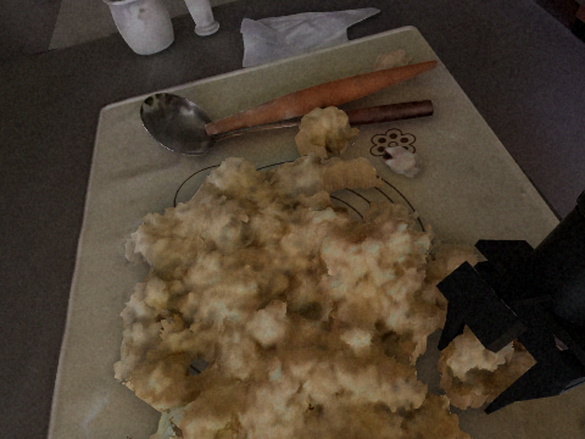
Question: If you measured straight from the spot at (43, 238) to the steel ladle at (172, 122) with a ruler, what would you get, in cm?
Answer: 20.9 centimetres

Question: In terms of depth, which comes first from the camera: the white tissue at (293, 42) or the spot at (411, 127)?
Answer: the spot at (411, 127)

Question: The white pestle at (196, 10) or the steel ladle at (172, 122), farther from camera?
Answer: the white pestle

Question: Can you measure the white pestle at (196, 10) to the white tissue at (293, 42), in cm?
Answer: 18.1 centimetres

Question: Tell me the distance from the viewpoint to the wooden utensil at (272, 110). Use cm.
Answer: 57.8 centimetres

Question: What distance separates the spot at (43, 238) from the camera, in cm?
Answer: 55.3 centimetres

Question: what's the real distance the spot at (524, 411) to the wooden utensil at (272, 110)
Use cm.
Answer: 43.1 centimetres

